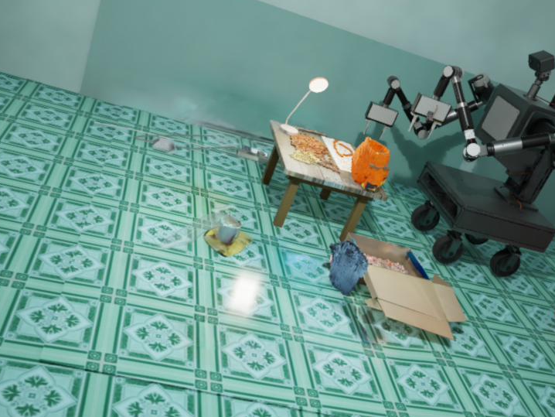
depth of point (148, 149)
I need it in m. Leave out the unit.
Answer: 3.21
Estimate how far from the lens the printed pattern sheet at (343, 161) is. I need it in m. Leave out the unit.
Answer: 3.11
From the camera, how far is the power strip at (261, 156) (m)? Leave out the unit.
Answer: 3.60
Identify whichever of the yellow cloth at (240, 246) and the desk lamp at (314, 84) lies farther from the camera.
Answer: desk lamp
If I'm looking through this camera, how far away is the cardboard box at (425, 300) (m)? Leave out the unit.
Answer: 2.61
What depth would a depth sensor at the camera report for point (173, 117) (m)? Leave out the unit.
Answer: 3.73
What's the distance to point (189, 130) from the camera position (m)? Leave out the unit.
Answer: 3.66
